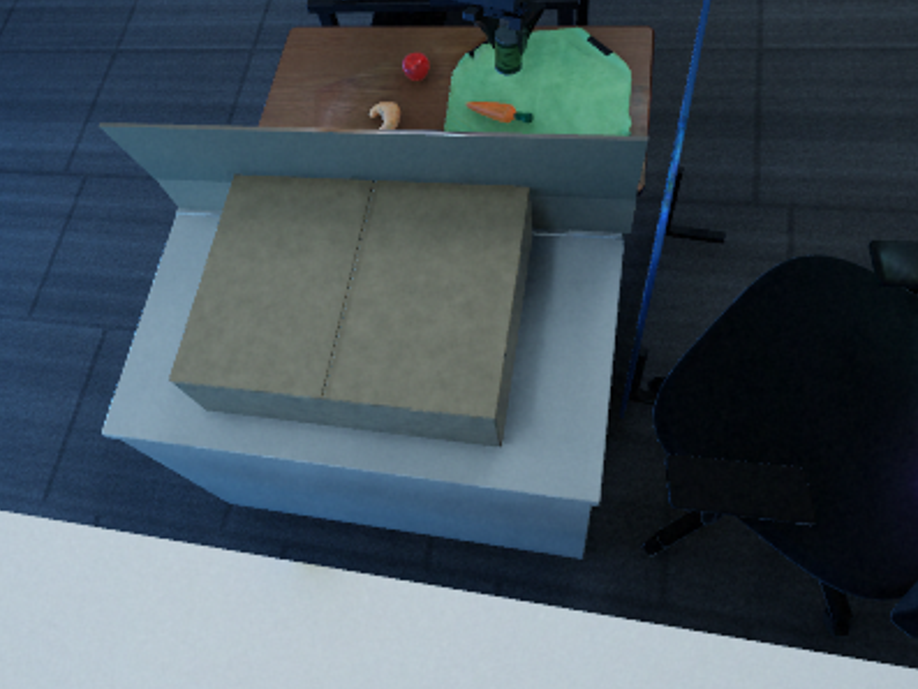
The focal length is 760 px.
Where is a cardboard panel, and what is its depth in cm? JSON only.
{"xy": [595, 176], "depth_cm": 111.3}
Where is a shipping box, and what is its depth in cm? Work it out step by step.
Pixel: (285, 341)
Endpoints: (201, 278), (519, 317)
Span in pixels = sqrt((519 - 201)^2 + (317 - 278)^2) = 320 px
Physical span: about 51.0 cm
Distance from the camera = focal length * physical span / span in pixels = 760 * 51.0 / 320 = 121.1 cm
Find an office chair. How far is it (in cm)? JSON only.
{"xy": [886, 463], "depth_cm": 118.1}
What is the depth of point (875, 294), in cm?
128.9
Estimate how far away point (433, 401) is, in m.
1.062
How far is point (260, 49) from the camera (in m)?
2.427
